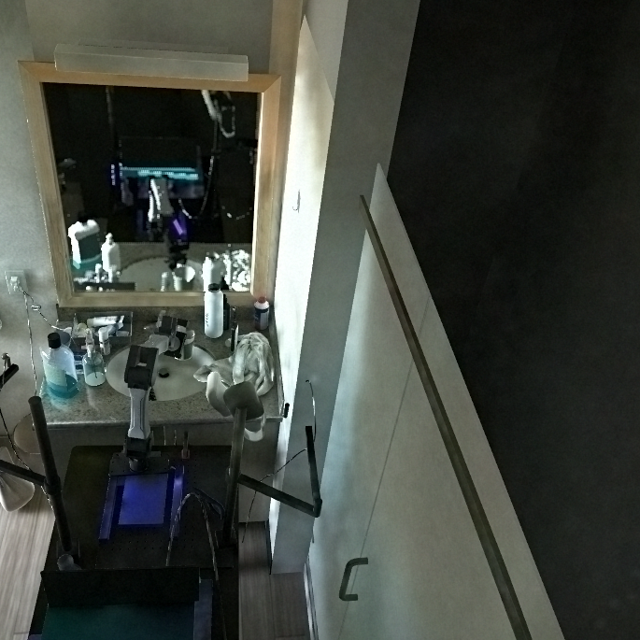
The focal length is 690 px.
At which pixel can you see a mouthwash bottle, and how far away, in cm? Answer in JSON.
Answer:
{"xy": [57, 372], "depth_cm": 245.3}

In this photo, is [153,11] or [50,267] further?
[50,267]

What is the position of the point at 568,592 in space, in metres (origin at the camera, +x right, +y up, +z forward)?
(0.852, -0.935, 2.367)

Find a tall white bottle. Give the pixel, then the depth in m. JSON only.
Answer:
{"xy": [211, 311], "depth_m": 2.759}

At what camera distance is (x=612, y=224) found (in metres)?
2.089

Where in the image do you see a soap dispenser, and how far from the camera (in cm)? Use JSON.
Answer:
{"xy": [95, 375], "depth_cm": 255.8}

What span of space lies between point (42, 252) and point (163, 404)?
746 millimetres

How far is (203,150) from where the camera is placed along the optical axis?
8.054 ft

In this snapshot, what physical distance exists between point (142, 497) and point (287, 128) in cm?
137.1

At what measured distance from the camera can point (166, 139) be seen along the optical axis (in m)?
2.409

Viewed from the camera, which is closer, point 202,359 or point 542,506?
point 542,506

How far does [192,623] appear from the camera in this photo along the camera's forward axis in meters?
1.940

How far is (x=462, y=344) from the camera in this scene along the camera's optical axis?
3270 mm

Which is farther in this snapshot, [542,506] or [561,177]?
[542,506]

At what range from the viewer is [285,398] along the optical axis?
2.515 metres

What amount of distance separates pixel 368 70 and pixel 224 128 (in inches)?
37.33

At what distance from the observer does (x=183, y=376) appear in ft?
9.455

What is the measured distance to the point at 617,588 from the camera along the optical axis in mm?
2088

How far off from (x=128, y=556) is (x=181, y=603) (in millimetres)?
312

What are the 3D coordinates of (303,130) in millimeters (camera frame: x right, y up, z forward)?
(-52, 588, 2128)
